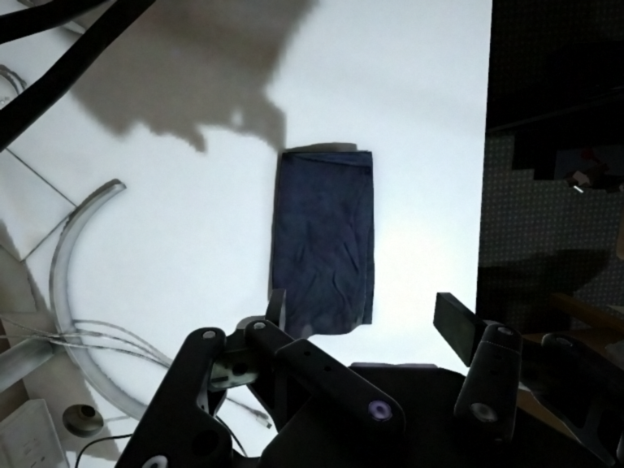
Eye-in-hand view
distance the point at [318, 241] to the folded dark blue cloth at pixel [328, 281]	5.6 cm.
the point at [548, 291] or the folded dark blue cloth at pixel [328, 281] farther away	The point at [548, 291].
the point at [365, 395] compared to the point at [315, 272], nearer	The point at [365, 395].
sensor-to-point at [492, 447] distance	6.1 cm.
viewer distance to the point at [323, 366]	8.0 cm.
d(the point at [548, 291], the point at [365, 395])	166.7 cm.
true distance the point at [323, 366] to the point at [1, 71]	50.8 cm.
